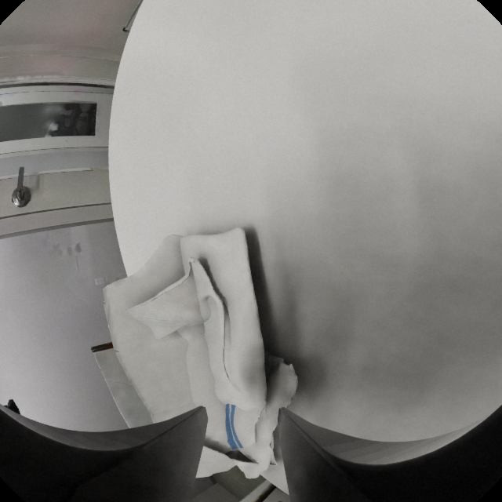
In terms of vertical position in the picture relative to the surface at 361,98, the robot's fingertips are further down.
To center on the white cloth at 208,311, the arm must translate left.
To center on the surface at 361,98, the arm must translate right.
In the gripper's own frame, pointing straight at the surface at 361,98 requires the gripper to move up.
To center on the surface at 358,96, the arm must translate right.
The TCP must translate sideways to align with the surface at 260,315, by 0.9 centimeters right.
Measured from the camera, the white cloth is 13.5 centimeters away.
